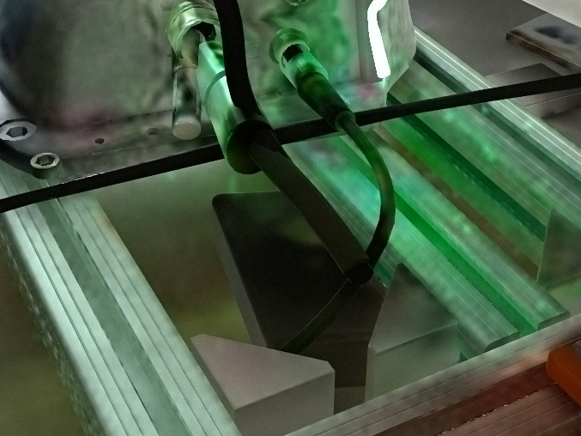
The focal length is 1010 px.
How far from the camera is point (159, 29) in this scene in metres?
0.404

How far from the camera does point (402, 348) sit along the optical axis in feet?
1.142

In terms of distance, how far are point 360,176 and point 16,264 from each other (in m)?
0.146

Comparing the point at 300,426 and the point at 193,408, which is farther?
the point at 300,426

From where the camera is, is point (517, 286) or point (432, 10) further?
point (432, 10)

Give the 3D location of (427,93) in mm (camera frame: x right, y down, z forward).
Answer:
(65, -59, 476)

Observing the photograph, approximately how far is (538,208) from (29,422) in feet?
0.718

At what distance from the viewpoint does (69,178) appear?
421mm

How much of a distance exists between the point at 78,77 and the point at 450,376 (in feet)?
0.626

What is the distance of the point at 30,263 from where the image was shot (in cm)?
37.8

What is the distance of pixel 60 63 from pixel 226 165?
0.121 meters

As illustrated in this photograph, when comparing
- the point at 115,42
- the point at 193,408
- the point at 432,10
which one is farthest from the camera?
the point at 432,10

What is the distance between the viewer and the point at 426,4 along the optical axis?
4.333 feet

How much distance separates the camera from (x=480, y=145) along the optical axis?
44.4 cm

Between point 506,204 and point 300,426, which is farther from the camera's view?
point 506,204

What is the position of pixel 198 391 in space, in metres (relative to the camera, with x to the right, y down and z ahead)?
(-0.030, 0.056, 0.326)

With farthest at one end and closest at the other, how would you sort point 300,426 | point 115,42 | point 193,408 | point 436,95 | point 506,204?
point 436,95, point 506,204, point 115,42, point 300,426, point 193,408

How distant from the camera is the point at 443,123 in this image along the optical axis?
467mm

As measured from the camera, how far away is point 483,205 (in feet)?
1.495

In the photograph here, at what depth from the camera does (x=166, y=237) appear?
455 mm

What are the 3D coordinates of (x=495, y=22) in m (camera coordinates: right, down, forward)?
(0.262, -0.249, 1.278)

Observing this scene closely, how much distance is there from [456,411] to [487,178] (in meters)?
0.160

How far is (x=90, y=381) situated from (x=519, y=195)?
0.201m
